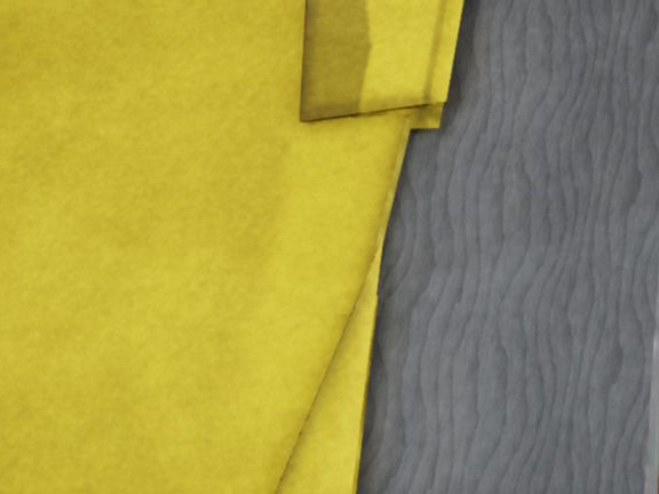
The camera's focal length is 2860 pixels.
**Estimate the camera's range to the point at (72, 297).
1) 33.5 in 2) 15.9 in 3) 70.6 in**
1

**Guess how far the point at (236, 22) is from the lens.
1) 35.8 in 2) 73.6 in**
1

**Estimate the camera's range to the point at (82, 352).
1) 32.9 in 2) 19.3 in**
1

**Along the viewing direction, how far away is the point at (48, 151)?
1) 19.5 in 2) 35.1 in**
2

